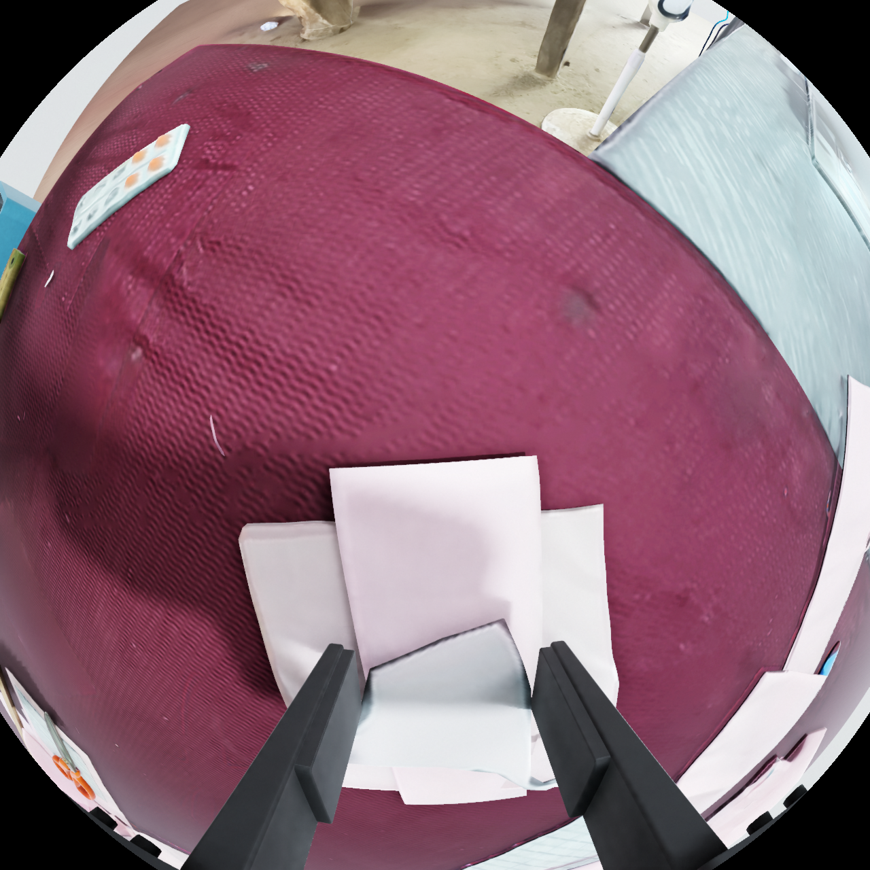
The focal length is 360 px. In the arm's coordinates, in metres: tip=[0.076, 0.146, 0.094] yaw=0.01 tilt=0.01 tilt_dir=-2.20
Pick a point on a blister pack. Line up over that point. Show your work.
Blister pack: at (144, 160)
Where the gripper would land: (445, 644)
Gap right in the image ≈ -0.153 m
Gap up in the image ≈ 0.206 m
Image right, in the arm's axes = (cos(yaw), sin(yaw)) = (cos(0.01), sin(0.01)) = (1.000, 0.010)
Image up, in the arm's axes = (-sin(yaw), cos(yaw)) = (-0.010, 1.000)
Move = gap right · image right + gap up · image up = -0.153 · (1.000, 0.010) + 0.206 · (-0.010, 1.000) = (-0.155, 0.204) m
New position = tip + move = (0.076, 0.146) + (-0.155, 0.204) = (-0.079, 0.350) m
Length of the move = √((-0.155)² + 0.204²) = 0.256 m
Lined up before moving (within 0.02 m)? 0.256 ≥ 0.02, so no
